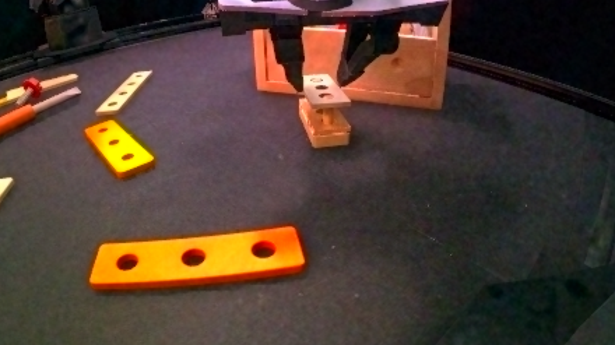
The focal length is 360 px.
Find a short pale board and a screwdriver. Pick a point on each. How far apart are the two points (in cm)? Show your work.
Short pale board: at (313, 95), depth ≈ 27.7 cm
Screwdriver: at (17, 116), depth ≈ 33.2 cm
Gap in the image plane ≈ 32.7 cm
Depth gap = 33.2 − 27.7 = 5.5 cm
Total distance = √(gap in the image plane² + depth gap²) = √(32.7² + 5.5²) = 33.2 cm
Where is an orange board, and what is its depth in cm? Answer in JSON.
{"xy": [157, 260], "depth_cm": 16.5}
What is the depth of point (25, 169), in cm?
25.8
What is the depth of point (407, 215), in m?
0.198
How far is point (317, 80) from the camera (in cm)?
31.1
